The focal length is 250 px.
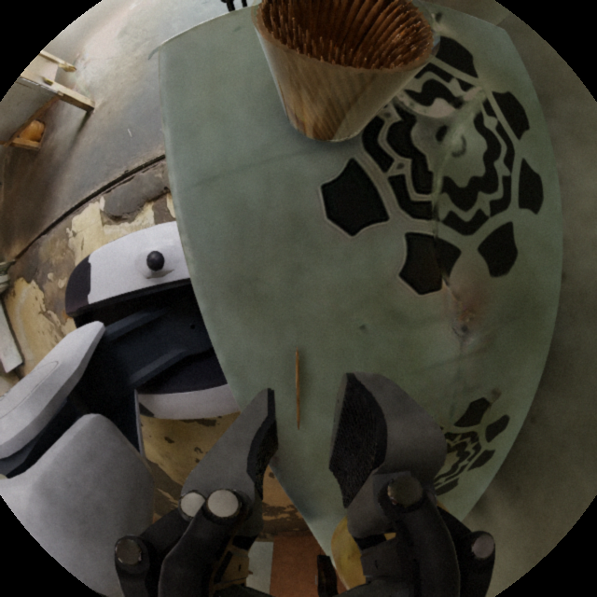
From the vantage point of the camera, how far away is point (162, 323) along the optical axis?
62.4cm

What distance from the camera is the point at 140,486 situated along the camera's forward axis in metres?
0.181

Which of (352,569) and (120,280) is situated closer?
(352,569)

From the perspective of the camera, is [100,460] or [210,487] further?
[100,460]

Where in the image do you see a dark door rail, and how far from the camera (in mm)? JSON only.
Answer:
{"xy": [118, 179], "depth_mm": 775}

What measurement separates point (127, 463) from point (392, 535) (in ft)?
0.902

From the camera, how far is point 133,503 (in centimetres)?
15.4

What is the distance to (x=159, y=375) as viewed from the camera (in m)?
0.673

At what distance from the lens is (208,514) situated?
0.120ft

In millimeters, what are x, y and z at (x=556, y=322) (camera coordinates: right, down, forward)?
(217, 20, 125)

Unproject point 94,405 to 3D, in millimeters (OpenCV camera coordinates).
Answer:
(-477, 250, 398)

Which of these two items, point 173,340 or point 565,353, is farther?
point 173,340

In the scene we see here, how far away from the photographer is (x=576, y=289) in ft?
0.328

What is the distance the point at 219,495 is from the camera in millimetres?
40

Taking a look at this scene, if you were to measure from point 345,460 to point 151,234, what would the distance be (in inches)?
24.47

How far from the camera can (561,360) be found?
0.118m

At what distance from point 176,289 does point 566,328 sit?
3.029 ft

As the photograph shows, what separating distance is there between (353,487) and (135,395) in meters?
0.648
